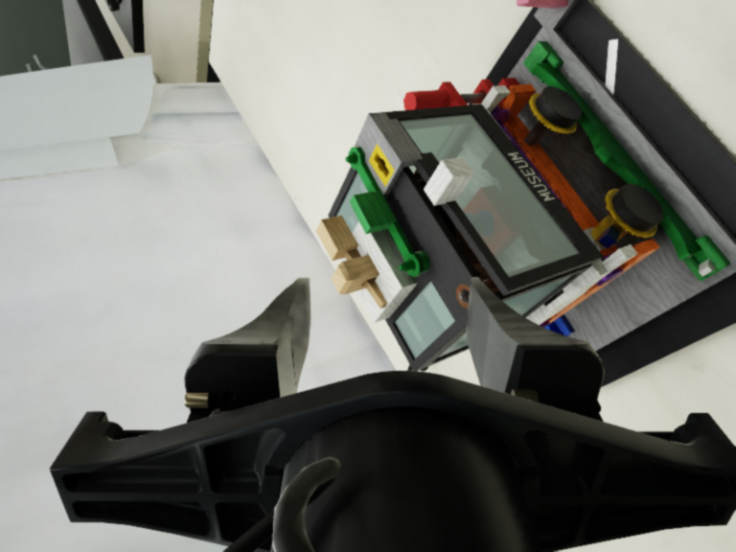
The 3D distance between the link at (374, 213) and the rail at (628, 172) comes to 7.9 inches.
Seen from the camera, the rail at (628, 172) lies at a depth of 15.3 inches.
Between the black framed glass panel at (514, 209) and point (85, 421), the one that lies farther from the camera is the black framed glass panel at (514, 209).
